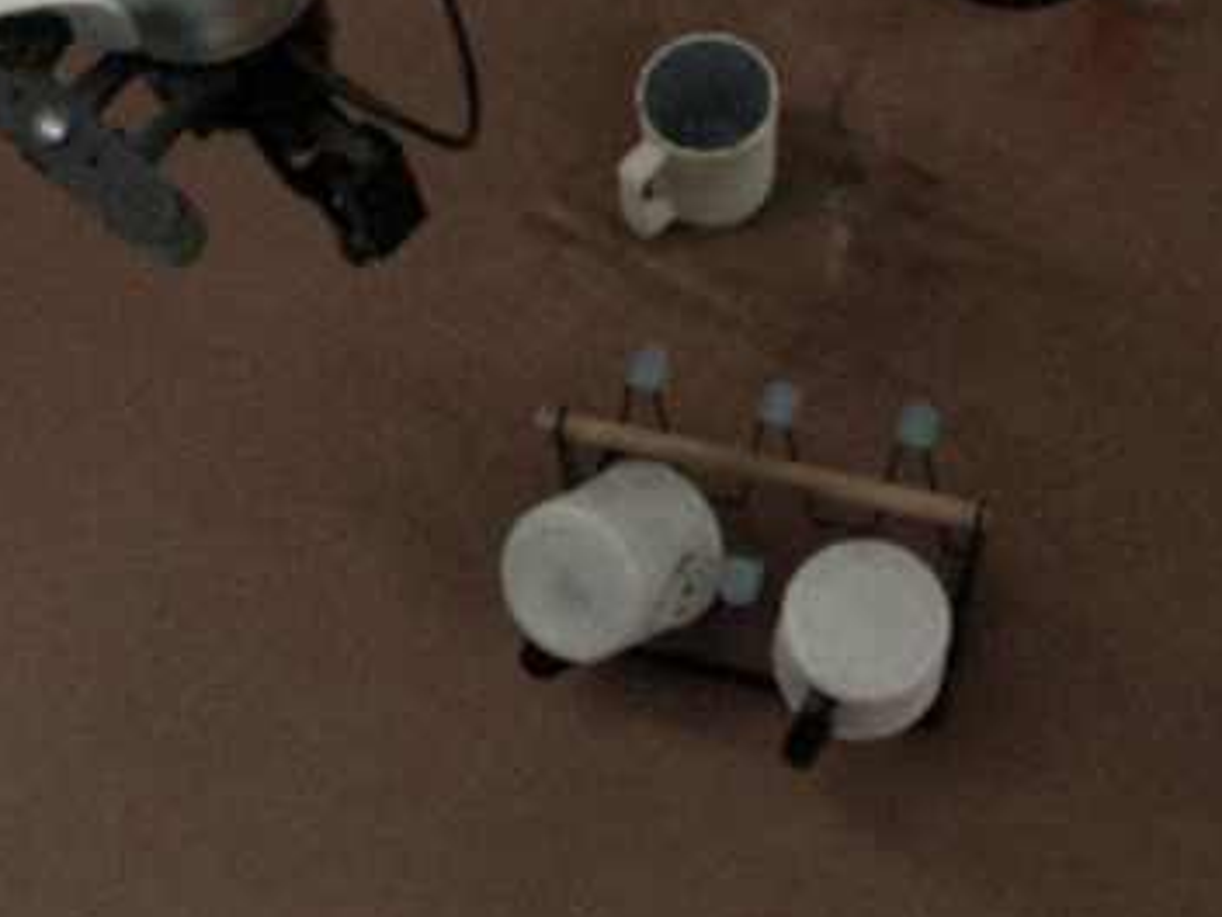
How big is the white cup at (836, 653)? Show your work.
Real size ~ 9.6 cm
Endpoints: (774, 660), (947, 642)
Size in pixels = sqrt((947 - 774)**2 + (660 - 642)**2) = 174 px
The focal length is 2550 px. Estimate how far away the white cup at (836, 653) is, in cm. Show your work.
Depth = focal length * real size / size in pixels = 2550 * 9.6 / 174 = 140.7 cm
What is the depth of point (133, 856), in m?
1.462
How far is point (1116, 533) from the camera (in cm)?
148.5
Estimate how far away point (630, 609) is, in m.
1.340
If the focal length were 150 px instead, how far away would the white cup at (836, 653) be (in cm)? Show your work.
Depth = focal length * real size / size in pixels = 150 * 9.6 / 174 = 8.3 cm
